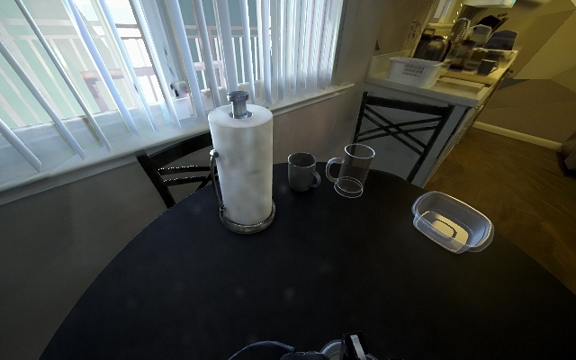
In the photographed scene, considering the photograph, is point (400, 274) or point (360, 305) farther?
point (400, 274)

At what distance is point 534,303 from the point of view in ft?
1.41

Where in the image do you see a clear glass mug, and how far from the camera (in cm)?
(352, 183), 62.6 cm

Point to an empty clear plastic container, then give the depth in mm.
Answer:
[469,226], 573 mm

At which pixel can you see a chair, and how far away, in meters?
(190,144), 0.693 meters

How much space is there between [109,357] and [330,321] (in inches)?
15.17

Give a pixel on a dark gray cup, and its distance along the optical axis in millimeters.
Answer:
[296, 168], 604 millimeters

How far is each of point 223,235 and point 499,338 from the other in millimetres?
608

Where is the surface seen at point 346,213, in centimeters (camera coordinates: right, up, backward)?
(17.5, -10.2, -60.5)

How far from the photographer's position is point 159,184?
0.62 metres

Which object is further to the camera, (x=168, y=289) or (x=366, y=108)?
(x=366, y=108)

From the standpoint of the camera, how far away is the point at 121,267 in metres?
0.45

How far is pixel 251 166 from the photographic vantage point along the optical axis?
0.43 metres

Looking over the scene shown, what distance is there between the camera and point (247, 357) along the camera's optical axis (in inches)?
13.48

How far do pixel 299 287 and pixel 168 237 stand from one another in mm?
353

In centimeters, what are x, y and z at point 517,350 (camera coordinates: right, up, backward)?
(41.8, -31.0, -36.5)

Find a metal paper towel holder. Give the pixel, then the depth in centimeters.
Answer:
[253,227], 53.0 centimeters

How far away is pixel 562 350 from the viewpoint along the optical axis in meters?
0.37

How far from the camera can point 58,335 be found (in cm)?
35.6

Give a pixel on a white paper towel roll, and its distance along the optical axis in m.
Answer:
(242,173), 0.434 m

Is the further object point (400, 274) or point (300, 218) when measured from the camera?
point (300, 218)

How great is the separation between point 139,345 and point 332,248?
1.378ft

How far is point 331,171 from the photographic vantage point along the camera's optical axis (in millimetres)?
770
